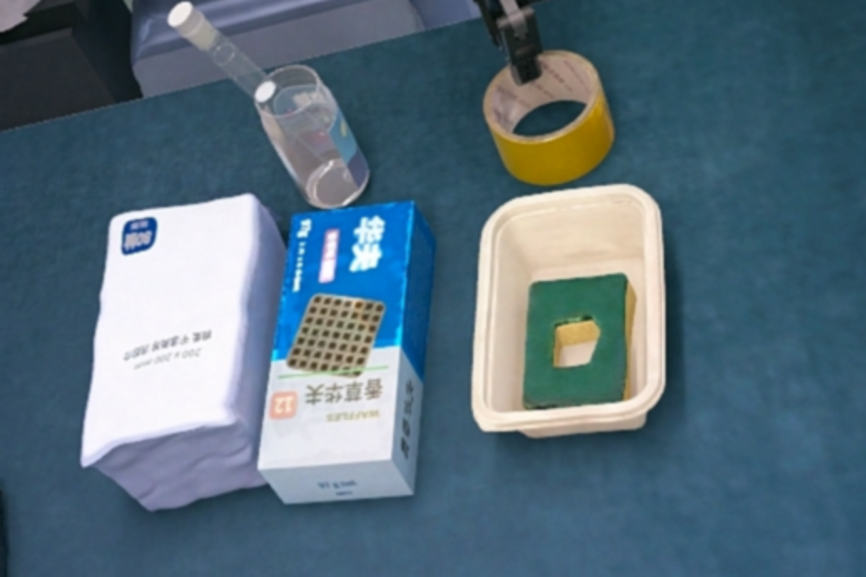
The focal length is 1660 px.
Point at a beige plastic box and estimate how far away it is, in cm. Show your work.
Location: (550, 245)
Endpoints: (568, 188), (568, 434)
Apparent size = 434 - 188 = 246 px
True size ≈ 17.5 cm
Depth = focal length × true size / apparent size = 1660 × 17.5 / 246 = 118.1 cm
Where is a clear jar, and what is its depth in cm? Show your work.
Location: (333, 149)
Endpoints: (277, 70), (345, 204)
Apparent size = √((345 - 277)² + (204 - 70)²) = 150 px
True size ≈ 11.6 cm
Depth = focal length × true size / apparent size = 1660 × 11.6 / 150 = 128.4 cm
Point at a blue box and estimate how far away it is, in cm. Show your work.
Location: (356, 352)
Endpoints: (274, 345), (426, 358)
Apparent size = √((426 - 274)² + (358 - 345)²) = 153 px
True size ≈ 10.7 cm
Depth = focal length × true size / apparent size = 1660 × 10.7 / 153 = 116.1 cm
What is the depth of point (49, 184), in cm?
138.2
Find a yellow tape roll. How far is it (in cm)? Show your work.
Location: (575, 156)
Endpoints: (495, 140), (605, 96)
Apparent size = √((605 - 495)² + (140 - 96)²) = 118 px
True size ≈ 8.7 cm
Depth = focal length × true size / apparent size = 1660 × 8.7 / 118 = 122.4 cm
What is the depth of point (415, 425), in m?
1.144
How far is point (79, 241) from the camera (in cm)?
133.6
